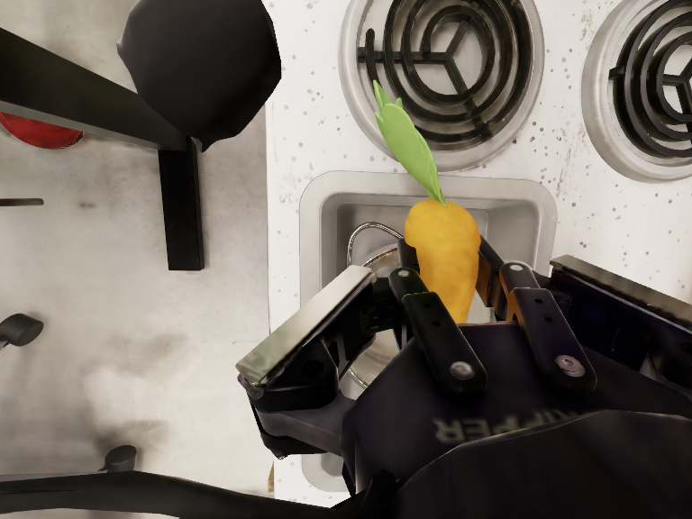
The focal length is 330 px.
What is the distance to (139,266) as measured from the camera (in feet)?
2.706

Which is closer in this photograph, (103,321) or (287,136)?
(287,136)

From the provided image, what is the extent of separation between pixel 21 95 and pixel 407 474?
1.710 ft

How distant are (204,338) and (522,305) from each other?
0.876 metres

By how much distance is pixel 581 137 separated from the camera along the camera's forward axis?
0.699 ft

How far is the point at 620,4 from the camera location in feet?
0.637

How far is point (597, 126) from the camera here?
20.4 cm

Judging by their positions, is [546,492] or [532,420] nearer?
[546,492]

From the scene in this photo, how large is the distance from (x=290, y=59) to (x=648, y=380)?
0.768 feet

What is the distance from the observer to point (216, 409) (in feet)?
2.929

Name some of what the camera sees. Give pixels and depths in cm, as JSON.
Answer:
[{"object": "carrot plush", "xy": [434, 224], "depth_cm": 14.5}]

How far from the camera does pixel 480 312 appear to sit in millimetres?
267

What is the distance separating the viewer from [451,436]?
0.216 ft

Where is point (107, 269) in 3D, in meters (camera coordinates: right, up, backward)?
(-0.533, -0.024, -0.828)

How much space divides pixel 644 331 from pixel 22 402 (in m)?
1.215

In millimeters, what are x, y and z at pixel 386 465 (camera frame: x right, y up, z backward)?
(8, -40, -63)

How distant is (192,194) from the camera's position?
75.5cm

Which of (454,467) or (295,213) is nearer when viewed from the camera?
(454,467)
